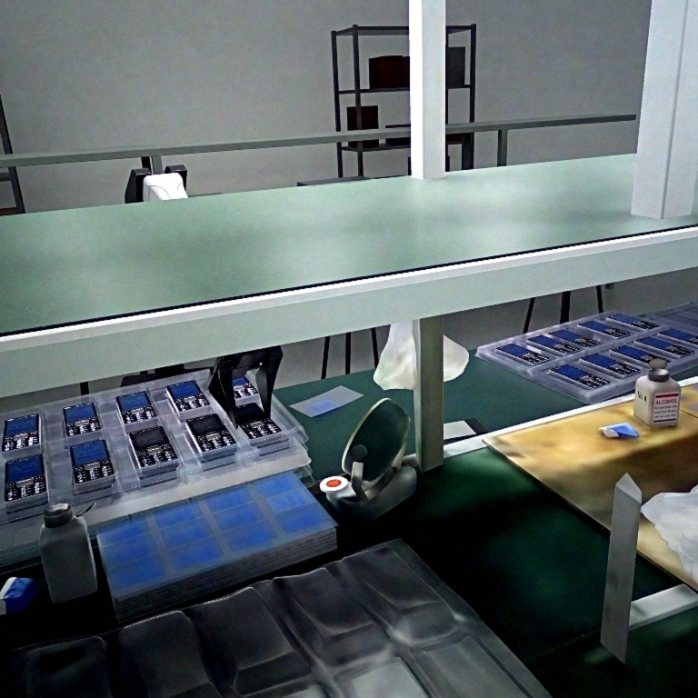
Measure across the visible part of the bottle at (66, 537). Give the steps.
Actual size ~ 11.4 cm
Endpoints: (66, 503), (68, 600)
Size in the image = sqrt((68 - 66)**2 + (600 - 503)**2) = 97 px
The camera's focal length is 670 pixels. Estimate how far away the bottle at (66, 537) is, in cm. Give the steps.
Distance = focal length * actual size / size in the image = 670 * 11.4 / 97 = 78.7 cm
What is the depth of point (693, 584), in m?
0.769
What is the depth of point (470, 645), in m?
0.662
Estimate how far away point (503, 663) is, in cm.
64.2
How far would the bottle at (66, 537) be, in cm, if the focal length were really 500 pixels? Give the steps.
Distance = focal length * actual size / size in the image = 500 * 11.4 / 97 = 58.8 cm
